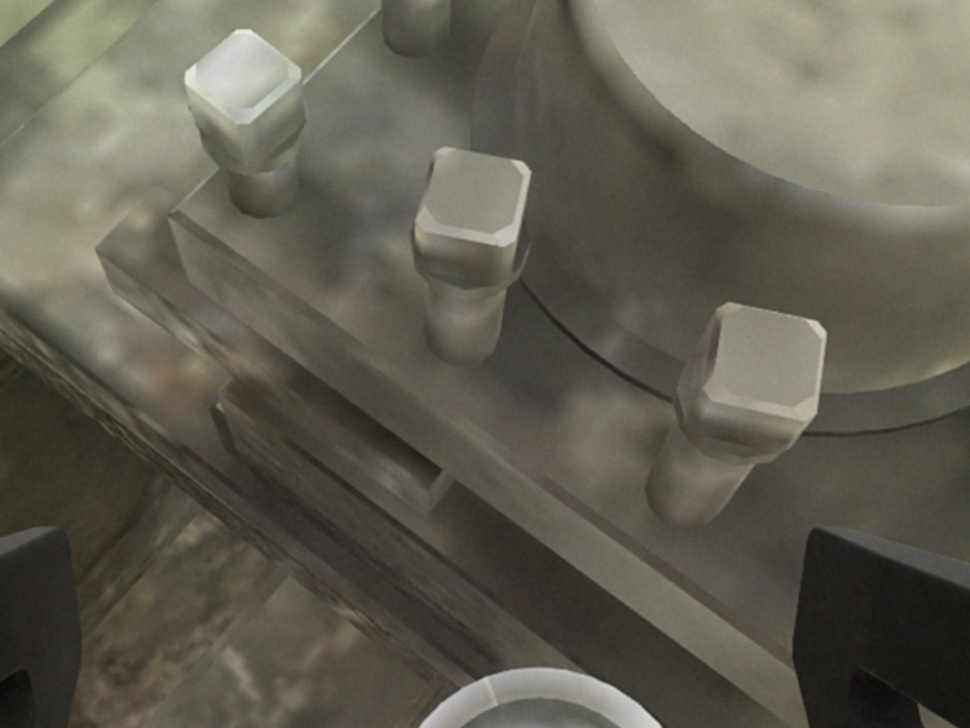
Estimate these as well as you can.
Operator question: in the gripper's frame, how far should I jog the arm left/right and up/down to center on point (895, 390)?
Right: 71 millimeters, then down: 13 millimeters.
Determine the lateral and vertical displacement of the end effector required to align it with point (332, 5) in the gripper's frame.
Left: 29 millimeters, then up: 18 millimeters.
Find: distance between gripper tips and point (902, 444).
Approx. 105 millimeters.
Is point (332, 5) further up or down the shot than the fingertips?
Up.
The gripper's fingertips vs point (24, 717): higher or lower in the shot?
Higher.
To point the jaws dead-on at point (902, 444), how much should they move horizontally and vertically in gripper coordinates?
Right: 73 millimeters, then down: 20 millimeters.
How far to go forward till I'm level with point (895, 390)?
Approx. 77 millimeters.
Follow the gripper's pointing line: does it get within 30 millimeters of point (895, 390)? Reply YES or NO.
NO.
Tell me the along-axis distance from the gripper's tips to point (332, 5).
Approx. 316 millimeters.
